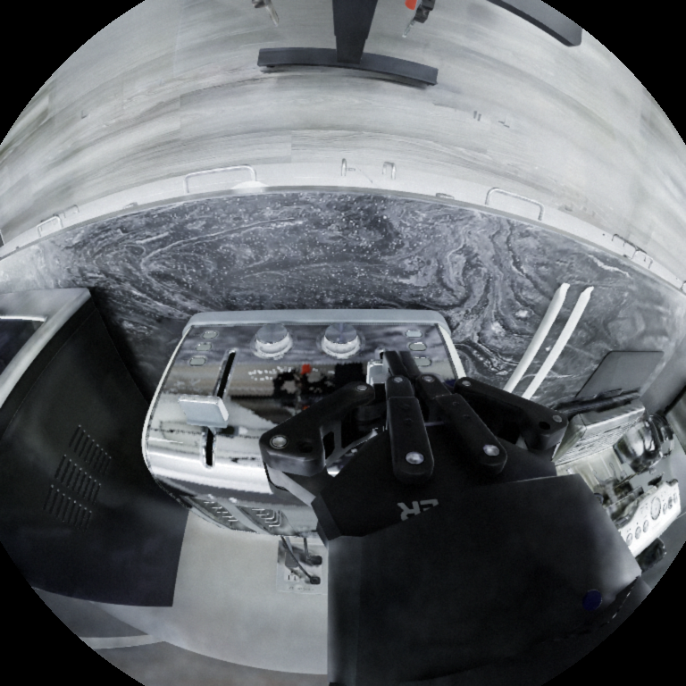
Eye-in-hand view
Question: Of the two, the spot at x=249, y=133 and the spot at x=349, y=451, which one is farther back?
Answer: spot at x=249, y=133

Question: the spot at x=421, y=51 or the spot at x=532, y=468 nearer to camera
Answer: spot at x=532, y=468

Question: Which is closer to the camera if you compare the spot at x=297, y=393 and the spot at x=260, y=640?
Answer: spot at x=297, y=393

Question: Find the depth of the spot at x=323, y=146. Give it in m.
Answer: 0.822

